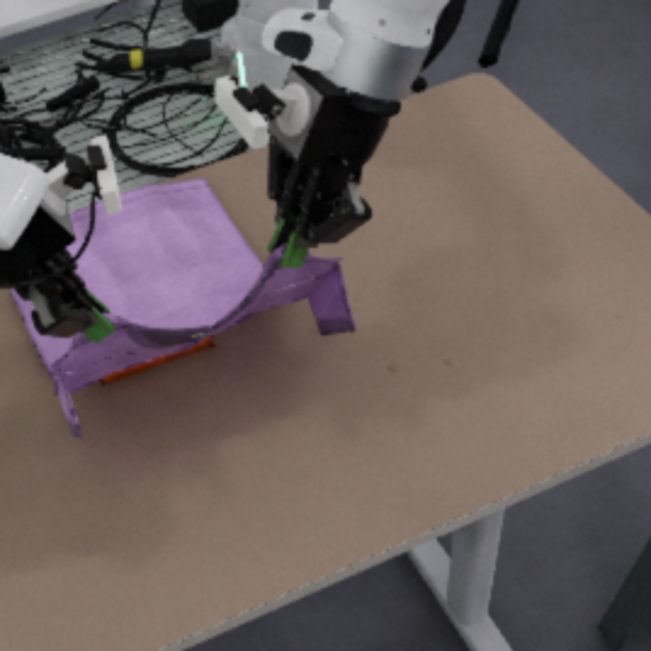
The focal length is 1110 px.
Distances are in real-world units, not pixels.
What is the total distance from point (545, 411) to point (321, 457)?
0.750ft

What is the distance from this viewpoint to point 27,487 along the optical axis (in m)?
1.085

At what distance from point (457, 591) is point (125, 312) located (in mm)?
912

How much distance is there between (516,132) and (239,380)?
0.526 metres

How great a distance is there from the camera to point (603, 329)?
1214mm

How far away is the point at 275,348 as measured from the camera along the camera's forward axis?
120.4 centimetres

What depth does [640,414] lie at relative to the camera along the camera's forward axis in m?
1.135

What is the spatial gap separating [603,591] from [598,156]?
1216 mm

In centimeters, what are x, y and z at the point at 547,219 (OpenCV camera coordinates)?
(25.7, -12.4, 133.3)

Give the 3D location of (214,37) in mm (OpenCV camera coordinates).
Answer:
(-186, -482, 1852)

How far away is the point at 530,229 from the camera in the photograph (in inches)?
52.06

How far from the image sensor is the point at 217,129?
1679mm

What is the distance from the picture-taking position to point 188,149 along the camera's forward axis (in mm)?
1649

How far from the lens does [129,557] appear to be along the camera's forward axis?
40.54 inches

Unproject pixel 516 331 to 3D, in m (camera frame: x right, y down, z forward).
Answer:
(0.201, 0.006, 1.214)

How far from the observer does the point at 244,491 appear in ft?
3.538
